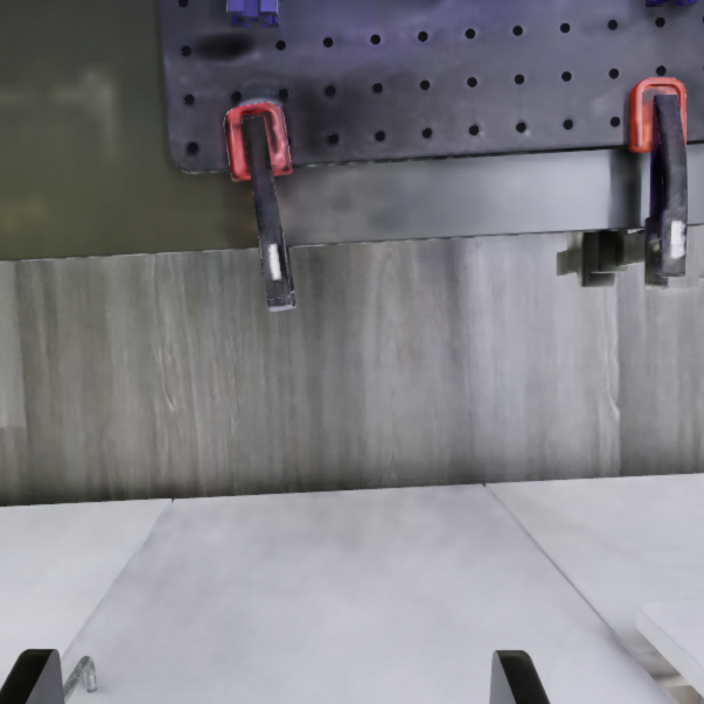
[request] What depth would a depth sensor at the camera report for point (x=384, y=288)?
A) 57.6 cm
B) 274.1 cm
C) 125.6 cm
[reply] C)
[request] Quick one: depth of point (x=591, y=698)?
A) 37.8 cm
B) 83.1 cm
C) 123.2 cm
D) 56.0 cm
[reply] D)
[request] Between point (x=235, y=394) and point (x=661, y=60), which is nearer the lens?
A) point (x=661, y=60)
B) point (x=235, y=394)
[reply] A)
[request] Of point (x=508, y=22) and point (x=91, y=277), which lies nearer to the camera?
A) point (x=508, y=22)
B) point (x=91, y=277)
[reply] A)
